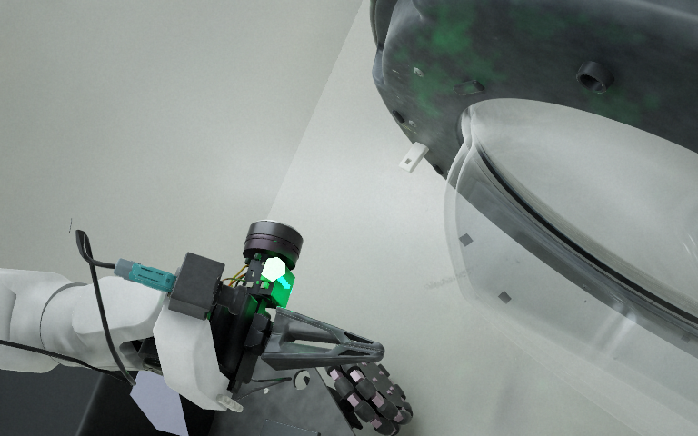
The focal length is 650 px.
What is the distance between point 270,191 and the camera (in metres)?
1.307

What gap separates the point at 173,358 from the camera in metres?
0.395

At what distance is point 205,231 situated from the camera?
135.2cm

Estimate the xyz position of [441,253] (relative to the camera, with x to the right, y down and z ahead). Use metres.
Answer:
(0.147, 0.057, 1.041)

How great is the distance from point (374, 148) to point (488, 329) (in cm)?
42.5

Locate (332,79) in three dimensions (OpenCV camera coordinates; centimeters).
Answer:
(-3.5, -29.0, 136.2)

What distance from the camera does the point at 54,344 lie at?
50.9 cm

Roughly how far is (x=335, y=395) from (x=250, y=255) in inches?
19.54

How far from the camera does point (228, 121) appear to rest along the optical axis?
1479 millimetres

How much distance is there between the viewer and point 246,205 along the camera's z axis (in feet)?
4.342

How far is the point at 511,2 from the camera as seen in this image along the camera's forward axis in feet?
0.845

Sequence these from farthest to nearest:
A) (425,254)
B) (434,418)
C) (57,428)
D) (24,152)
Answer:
1. (24,152)
2. (425,254)
3. (434,418)
4. (57,428)

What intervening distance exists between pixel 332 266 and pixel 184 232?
15.99 inches

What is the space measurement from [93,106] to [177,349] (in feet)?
5.274

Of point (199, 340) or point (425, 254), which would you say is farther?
point (425, 254)

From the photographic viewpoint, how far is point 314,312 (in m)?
1.117

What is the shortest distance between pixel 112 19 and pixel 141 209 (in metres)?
0.818

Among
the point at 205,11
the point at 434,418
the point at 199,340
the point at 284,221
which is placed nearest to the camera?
the point at 199,340

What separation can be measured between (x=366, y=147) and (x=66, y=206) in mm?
879

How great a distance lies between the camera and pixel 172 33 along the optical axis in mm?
1783

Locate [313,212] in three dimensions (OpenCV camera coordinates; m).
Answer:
(-0.067, -0.011, 1.223)

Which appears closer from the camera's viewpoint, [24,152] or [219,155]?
[219,155]
